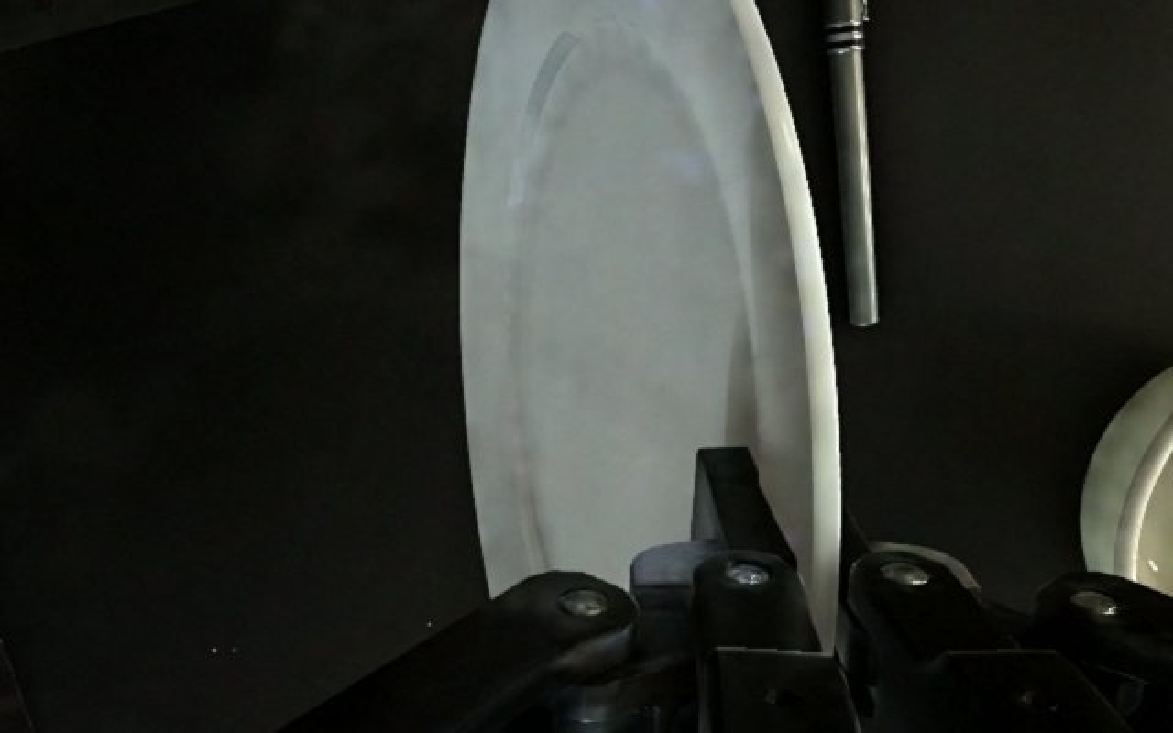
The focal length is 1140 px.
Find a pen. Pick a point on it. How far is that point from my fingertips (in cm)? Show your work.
Where the fingertips would meet: at (748, 508), depth ≈ 17.0 cm
Pen: at (858, 175), depth ≈ 34.9 cm
Ahead = object depth − fingertip depth = 34.9 − 17.0 = 17.9 cm
Right of the fingertips ≈ 5.9 cm
Down from the fingertips ≈ -8.0 cm
Distance = √(ahead² + right² + down²) = √(17.9² + 5.9² + (-8.0)²) = 20.5 cm
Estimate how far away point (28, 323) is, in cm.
33.2
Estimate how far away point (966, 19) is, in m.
0.355
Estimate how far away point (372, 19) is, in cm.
33.0
